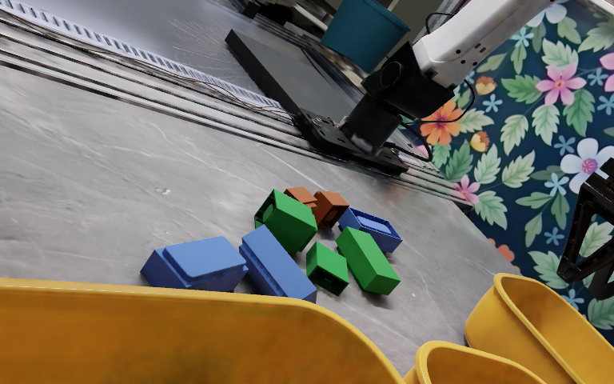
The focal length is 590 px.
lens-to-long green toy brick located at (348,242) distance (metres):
0.542
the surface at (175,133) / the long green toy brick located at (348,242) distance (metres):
0.190
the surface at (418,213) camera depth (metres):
0.810
